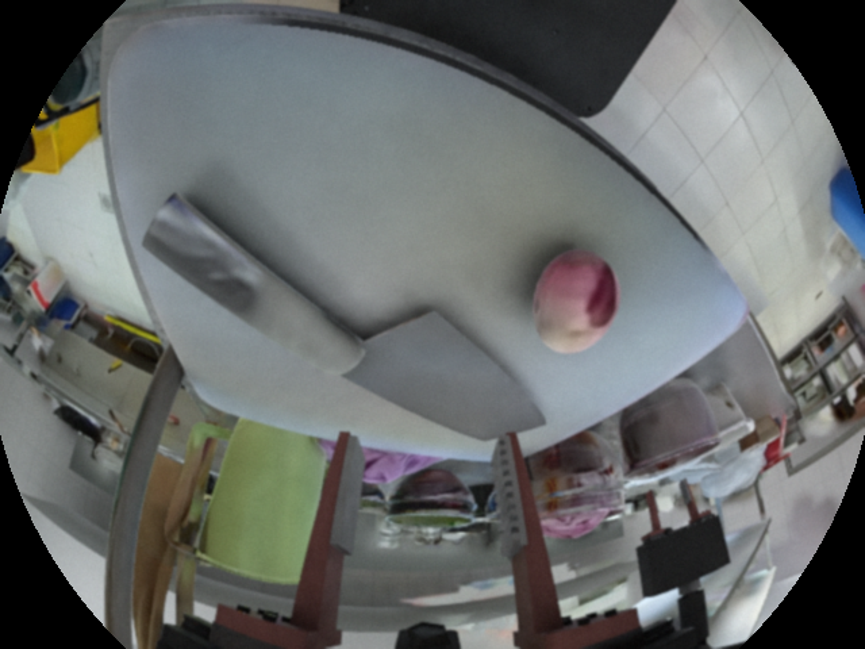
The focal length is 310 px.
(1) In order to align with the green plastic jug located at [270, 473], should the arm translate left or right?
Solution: left
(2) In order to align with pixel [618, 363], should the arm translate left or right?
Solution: right
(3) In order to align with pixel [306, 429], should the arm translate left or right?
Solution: left
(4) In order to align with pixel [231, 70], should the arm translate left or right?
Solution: left
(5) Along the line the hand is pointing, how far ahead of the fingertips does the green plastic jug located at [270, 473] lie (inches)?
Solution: approx. 3.1 in
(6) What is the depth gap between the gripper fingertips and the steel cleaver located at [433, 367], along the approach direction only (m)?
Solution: approx. 0.063 m
